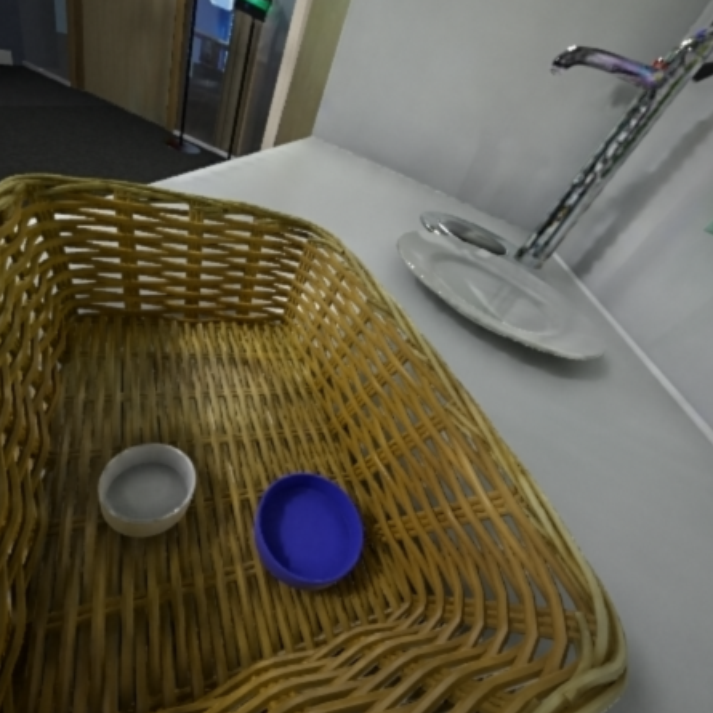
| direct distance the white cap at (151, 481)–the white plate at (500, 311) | 14 inches. |
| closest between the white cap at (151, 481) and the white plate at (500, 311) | The white cap. |
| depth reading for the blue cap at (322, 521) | 6 inches. |
